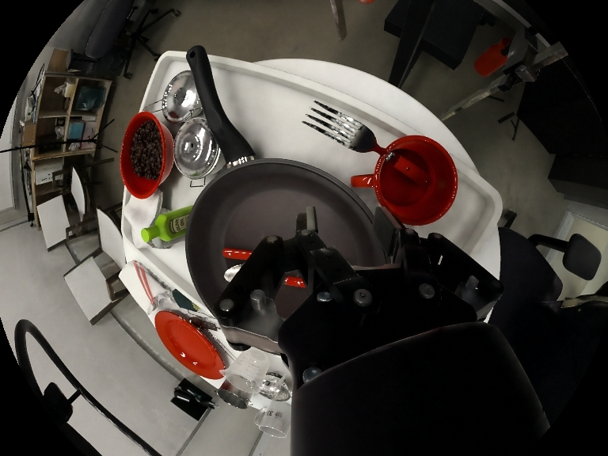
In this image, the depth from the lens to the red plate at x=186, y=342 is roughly 50.3 cm.
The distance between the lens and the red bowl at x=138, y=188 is 34.0 cm.
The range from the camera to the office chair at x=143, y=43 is 88.0 cm.
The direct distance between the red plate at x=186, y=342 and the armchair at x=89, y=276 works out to 130.4 cm.
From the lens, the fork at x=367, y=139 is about 17.1 cm away.
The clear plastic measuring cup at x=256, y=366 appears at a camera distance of 37.4 cm.
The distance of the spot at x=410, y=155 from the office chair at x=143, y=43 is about 195.5 cm.
